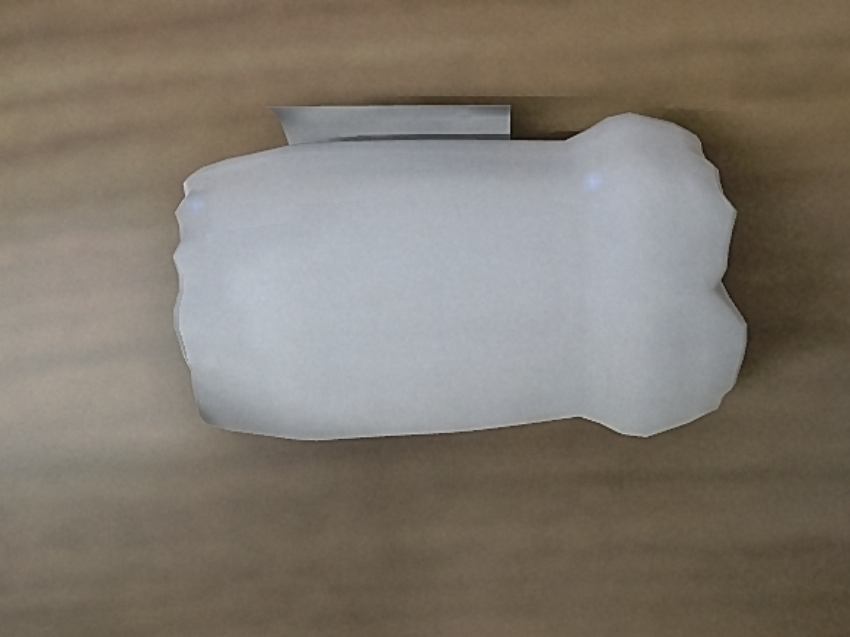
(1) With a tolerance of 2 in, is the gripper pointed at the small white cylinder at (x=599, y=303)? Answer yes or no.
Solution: yes
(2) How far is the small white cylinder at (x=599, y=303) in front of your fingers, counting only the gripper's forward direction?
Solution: 0.019 m
